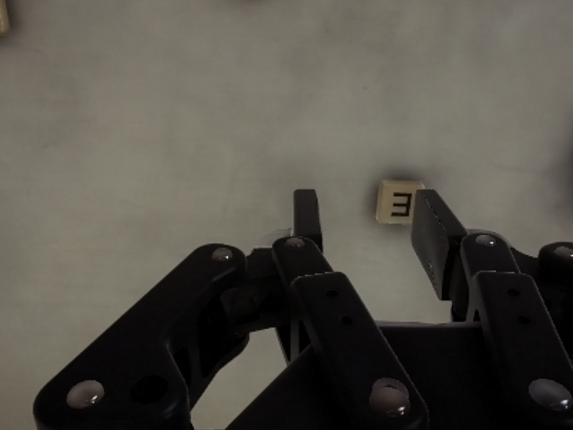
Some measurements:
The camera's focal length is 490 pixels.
Prompt: Guess how far pixel (486, 143) is from the lens. In meters, please.
Response: ~0.210m

Prompt: quick q: pixel (398, 420) farther from cam than pixel (80, 303)? Write 1 for yes and 0 for no.
Response: 0

Prompt: Tell me the distance from the viewpoint to pixel (453, 379). In meters, please.
Response: ~0.086m

Prompt: Tell me if pixel (50, 151) is nearer to the camera than 0.4m. Write 1 for yes and 0 for no.
Response: 1

Prompt: camera to pixel (530, 74) distance pls
In meters, please.
Response: ~0.198m

Prompt: From the camera, how far is pixel (154, 316) (meters)?
Response: ~0.100m

Prompt: Judging from the image, how far is pixel (154, 316) from pixel (50, 151) (meters)?
Response: ~0.138m

Prompt: How far is pixel (453, 379) to pixel (486, 143) (meters)?
Response: ~0.149m

